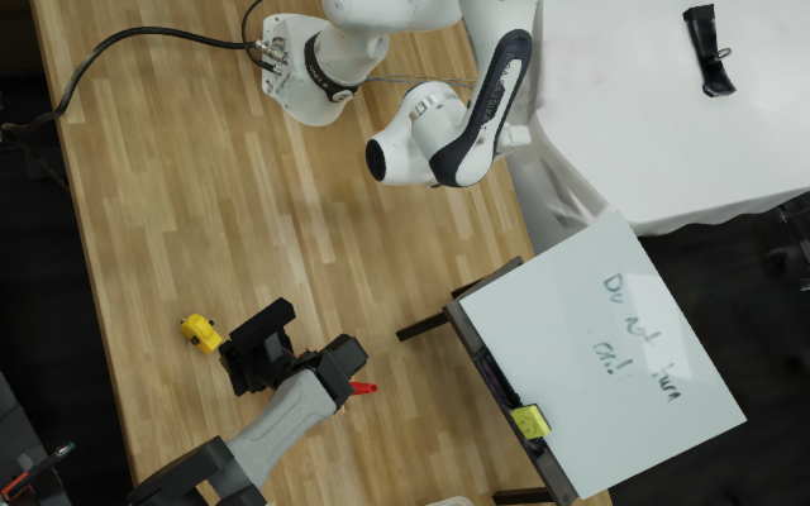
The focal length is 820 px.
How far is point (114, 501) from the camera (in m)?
1.866
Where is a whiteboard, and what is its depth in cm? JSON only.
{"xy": [624, 406], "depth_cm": 134.4}
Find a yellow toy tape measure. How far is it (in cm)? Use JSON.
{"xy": [206, 337], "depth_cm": 129.0}
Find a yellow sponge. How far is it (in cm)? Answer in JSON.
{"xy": [533, 425], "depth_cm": 133.0}
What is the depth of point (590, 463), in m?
1.371
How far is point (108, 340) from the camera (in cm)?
125.7
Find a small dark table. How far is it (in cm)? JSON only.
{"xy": [553, 483], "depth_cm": 136.8}
